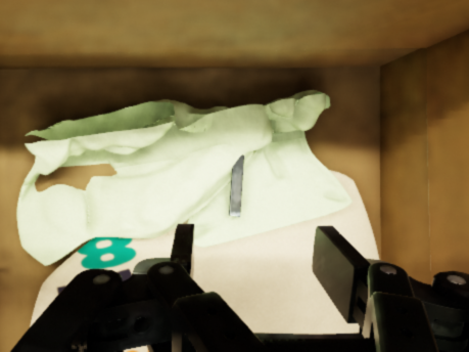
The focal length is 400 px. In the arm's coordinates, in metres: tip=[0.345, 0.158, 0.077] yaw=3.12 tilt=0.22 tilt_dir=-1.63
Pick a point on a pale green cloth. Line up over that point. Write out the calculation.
Pale green cloth: at (184, 159)
Where the gripper would land: (218, 200)
Offset right in the picture ≈ -0.028 m
Offset up in the picture ≈ 0.032 m
Picture right, in the arm's axes = (cos(yaw), sin(yaw)) = (cos(3.12), sin(3.12)) = (-1.000, 0.022)
Picture up, in the arm's axes = (-sin(yaw), cos(yaw)) = (-0.022, -1.000)
Move = offset right · picture right + offset up · picture up = -0.028 · (-1.000, 0.022) + 0.032 · (-0.022, -1.000) = (0.027, -0.033) m
Goal = tip + move = (0.345, 0.158) + (0.027, -0.033) = (0.372, 0.125) m
Length of the move = √(0.027² + (-0.033)²) = 0.043 m
Lined up before the move (within 0.02 m)? 0.043 ≥ 0.02, so no
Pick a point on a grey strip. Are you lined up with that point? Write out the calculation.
Grey strip: at (238, 177)
Where the gripper would land: (218, 200)
Offset right in the picture ≈ 0.015 m
Offset up in the picture ≈ 0.019 m
Picture right, in the arm's axes = (cos(yaw), sin(yaw)) = (cos(3.12), sin(3.12)) = (-1.000, 0.022)
Picture up, in the arm's axes = (-sin(yaw), cos(yaw)) = (-0.022, -1.000)
Move = offset right · picture right + offset up · picture up = 0.015 · (-1.000, 0.022) + 0.019 · (-0.022, -1.000) = (-0.015, -0.019) m
Goal = tip + move = (0.345, 0.158) + (-0.015, -0.019) = (0.330, 0.139) m
Length of the move = √((-0.015)² + (-0.019)²) = 0.024 m
Lined up (within 0.02 m)? 0.024 ≥ 0.02, so no
